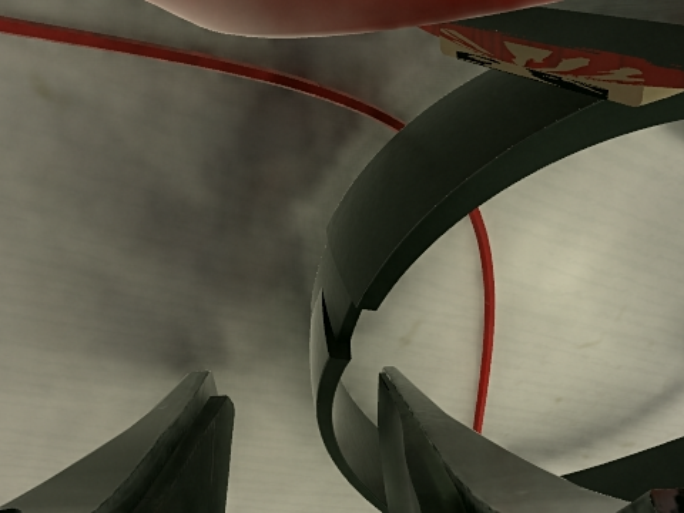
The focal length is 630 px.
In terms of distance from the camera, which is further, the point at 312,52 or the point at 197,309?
the point at 197,309

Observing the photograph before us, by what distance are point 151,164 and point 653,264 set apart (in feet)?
0.442

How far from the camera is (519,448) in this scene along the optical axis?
21.1 centimetres

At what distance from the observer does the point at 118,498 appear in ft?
0.258

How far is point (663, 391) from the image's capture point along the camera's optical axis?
0.214 meters

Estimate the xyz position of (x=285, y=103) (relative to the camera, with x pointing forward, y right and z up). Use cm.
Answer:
(11.7, -1.1, 2.9)

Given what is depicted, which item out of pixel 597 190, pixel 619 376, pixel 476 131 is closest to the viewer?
pixel 476 131

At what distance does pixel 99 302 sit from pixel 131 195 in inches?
1.07

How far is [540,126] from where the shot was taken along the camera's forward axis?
0.095 m

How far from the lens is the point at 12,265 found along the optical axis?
121 mm

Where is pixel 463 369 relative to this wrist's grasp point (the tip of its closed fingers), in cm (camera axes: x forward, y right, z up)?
(4.0, 4.5, -0.9)

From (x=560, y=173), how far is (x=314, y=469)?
0.110 meters

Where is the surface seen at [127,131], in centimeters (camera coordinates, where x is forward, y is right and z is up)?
(11.2, -3.9, 2.3)

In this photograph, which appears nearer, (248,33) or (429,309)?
(248,33)

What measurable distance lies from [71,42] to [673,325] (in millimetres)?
180

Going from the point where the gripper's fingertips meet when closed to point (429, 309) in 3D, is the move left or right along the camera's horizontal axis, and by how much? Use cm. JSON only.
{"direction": "right", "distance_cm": 3.3}

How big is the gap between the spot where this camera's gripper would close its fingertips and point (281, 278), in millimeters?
18

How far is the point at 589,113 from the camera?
0.310 feet

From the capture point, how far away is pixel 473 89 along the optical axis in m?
0.109

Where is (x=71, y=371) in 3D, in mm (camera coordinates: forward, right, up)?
(140, -62, -26)

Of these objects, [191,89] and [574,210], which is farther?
[574,210]

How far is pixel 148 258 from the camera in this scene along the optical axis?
0.422ft

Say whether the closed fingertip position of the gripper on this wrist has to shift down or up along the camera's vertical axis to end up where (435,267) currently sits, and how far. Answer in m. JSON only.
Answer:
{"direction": "up", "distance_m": 0.020}

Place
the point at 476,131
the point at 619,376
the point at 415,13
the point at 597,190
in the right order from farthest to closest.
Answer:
the point at 619,376 → the point at 597,190 → the point at 476,131 → the point at 415,13

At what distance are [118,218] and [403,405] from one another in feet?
0.214

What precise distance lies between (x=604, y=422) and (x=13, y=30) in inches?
8.13

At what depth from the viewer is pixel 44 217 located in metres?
0.117
